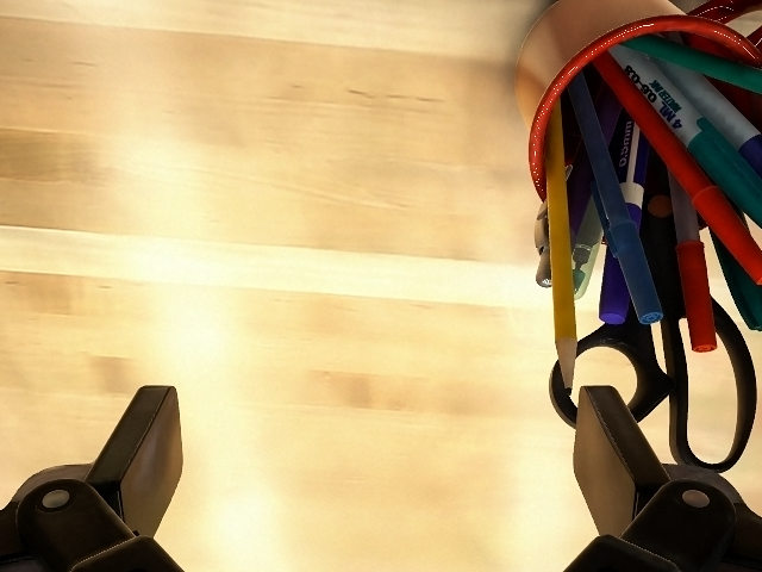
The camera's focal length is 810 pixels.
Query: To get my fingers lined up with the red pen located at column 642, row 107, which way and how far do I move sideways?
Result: right by 10.1 cm
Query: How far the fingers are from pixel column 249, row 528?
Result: 37.8 cm
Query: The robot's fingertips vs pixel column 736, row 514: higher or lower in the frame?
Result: higher
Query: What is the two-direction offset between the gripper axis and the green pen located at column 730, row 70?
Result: right by 12.3 cm / up by 5.5 cm
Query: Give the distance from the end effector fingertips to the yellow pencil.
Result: 10.9 cm
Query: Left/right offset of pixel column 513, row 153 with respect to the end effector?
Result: right by 6.4 cm
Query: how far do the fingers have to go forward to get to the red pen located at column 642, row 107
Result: 15.4 cm
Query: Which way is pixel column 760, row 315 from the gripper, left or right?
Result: right
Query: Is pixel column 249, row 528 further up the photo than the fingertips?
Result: no
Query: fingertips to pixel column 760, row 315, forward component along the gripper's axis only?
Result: 9.8 cm
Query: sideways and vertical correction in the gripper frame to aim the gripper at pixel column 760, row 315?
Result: right by 13.4 cm / down by 2.5 cm
